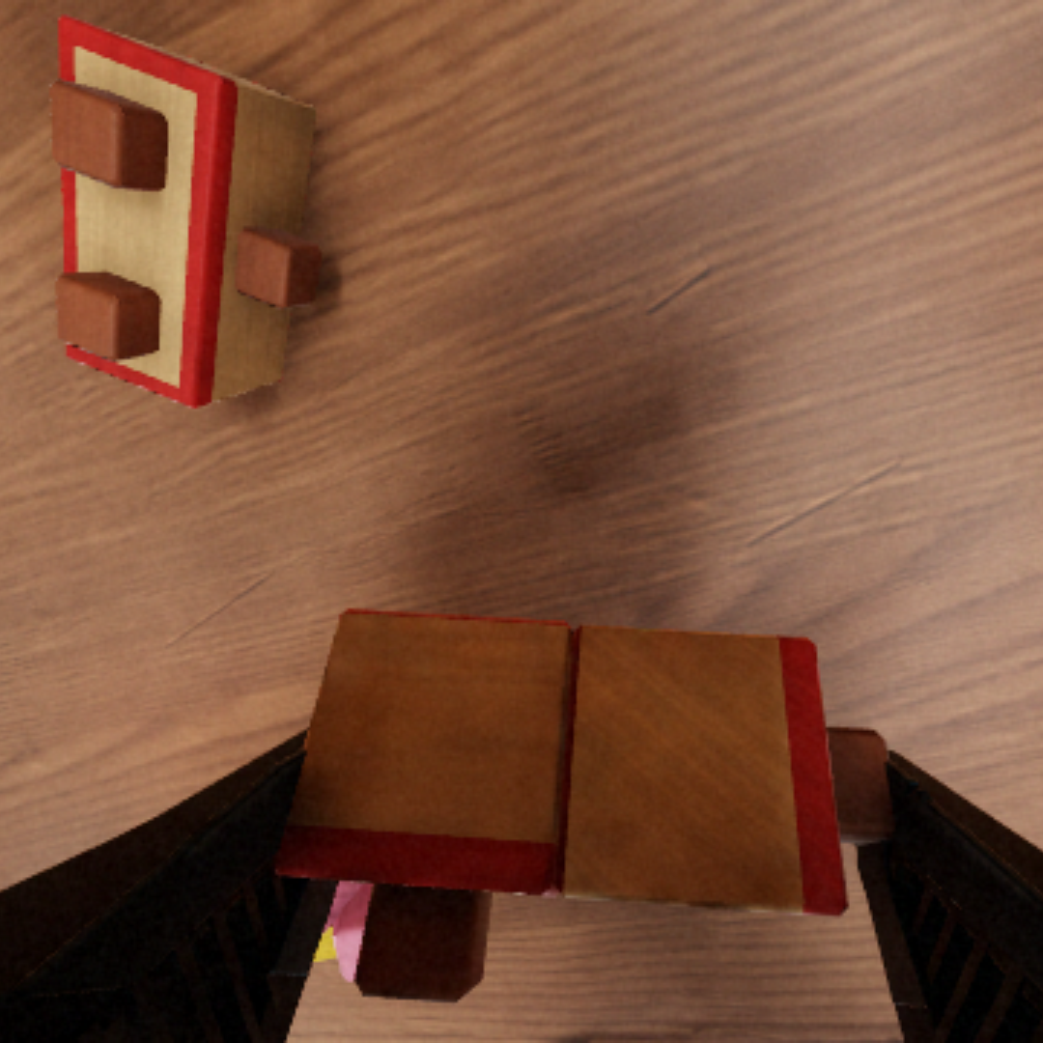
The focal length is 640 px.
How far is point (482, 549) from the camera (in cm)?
17.8
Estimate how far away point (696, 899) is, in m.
0.069
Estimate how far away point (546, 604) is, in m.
0.181
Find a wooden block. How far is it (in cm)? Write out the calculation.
Position in the image: (679, 757)
Endpoints: (720, 909), (740, 634)
Size in the image = √((740 - 720)² + (909 - 634)²) = 276 px
Physical size ≈ 3.1 cm
Distance = focal length · physical size / size in the image = 640 · 3.1 / 276 = 7.2 cm
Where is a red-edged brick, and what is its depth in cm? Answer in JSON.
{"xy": [143, 198], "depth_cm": 12.2}
